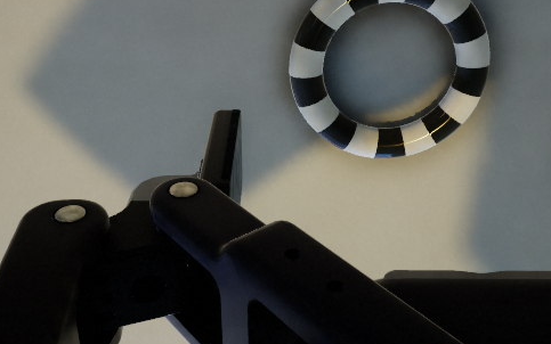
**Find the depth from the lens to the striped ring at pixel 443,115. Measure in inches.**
8 in

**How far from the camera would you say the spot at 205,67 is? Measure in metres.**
0.21 m

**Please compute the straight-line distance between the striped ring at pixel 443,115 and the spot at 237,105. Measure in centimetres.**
6 cm

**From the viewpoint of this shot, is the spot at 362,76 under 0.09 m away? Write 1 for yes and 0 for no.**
0

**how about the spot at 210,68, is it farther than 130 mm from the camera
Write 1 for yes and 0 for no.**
1

